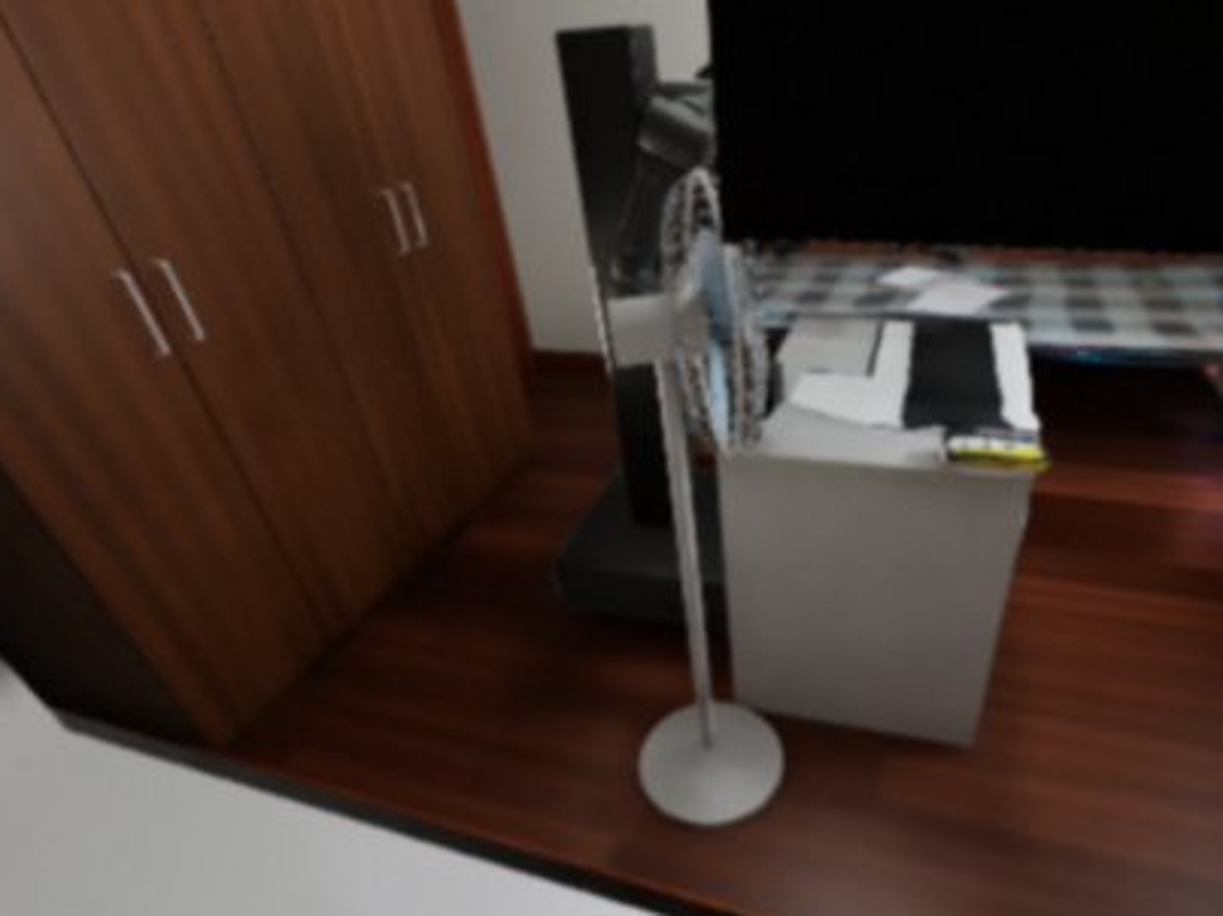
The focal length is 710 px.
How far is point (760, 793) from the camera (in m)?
1.598
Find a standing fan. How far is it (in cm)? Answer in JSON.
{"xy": [708, 771], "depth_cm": 162.5}
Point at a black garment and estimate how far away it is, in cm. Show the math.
Location: (942, 368)
Edges: (907, 373), (997, 373)
Apparent size = 997 - 907 = 90 px
Actual size ≈ 19.9 cm
Depth = focal length * actual size / apparent size = 710 * 19.9 / 90 = 157.0 cm
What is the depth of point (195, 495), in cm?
160.7
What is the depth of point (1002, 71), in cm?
47.9
